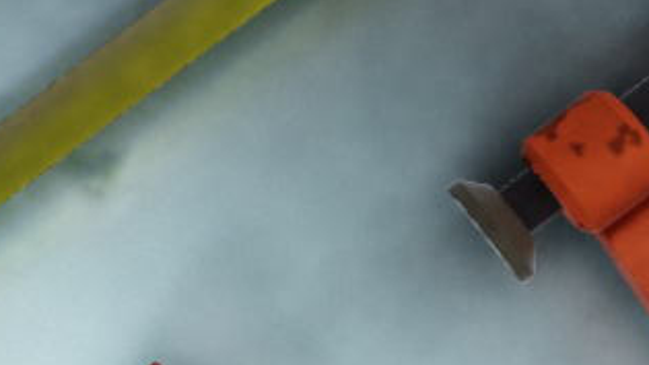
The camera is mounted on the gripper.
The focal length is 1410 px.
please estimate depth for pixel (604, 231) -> 0.200 m
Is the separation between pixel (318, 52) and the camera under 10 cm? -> no
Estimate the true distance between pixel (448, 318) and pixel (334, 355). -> 0.018 m
